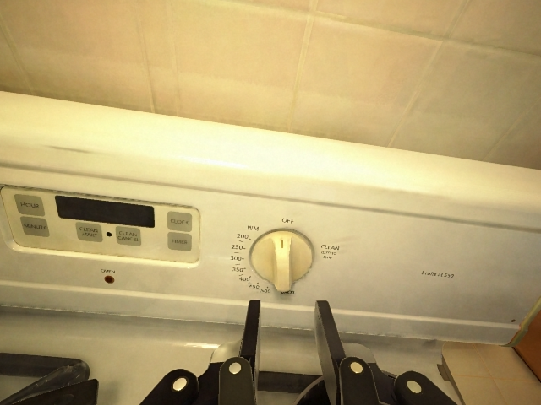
(1) What is the fingertip distance to the oven dial located at column 282, row 256 in cm? No need to be exact. Number only.
Solution: 5
(2) I need to point straight at the spot at column 308, row 240. How much left/right, how much up/down in cm? No need to be exact. Number only. Use signs: + is right and down.
Solution: (2, -1)
(3) Lateral offset direction of the spot at column 454, row 388 relative to the TCP: left or right?
Solution: right
(4) up or down in the cam view to aim at the spot at column 454, row 388
Solution: down
(5) Horizontal and vertical move so the jaws point at the spot at column 505, row 358 in cm? No need to be exact. Number only. Count right and down as positive.
Solution: (33, 22)
